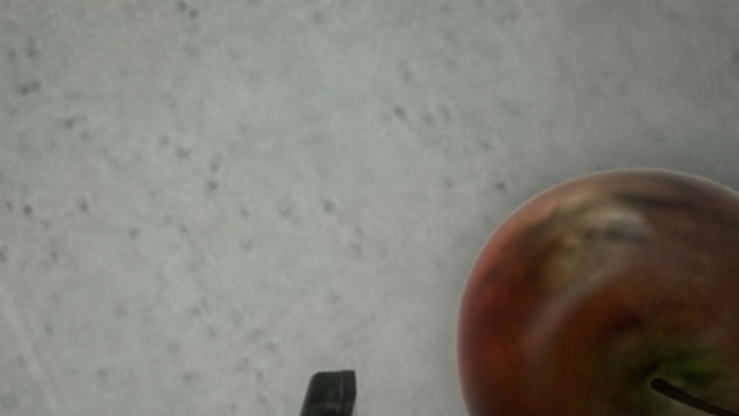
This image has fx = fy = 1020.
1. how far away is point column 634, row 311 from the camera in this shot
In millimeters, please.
Roughly 156 mm.
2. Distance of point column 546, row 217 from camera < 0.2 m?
Yes.
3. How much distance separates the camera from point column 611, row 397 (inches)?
Roughly 6.3 in.
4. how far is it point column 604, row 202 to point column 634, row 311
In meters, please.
Roughly 0.019 m.
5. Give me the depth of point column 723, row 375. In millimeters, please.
Roughly 158 mm.
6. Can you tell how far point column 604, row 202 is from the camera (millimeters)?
Roughly 163 mm.
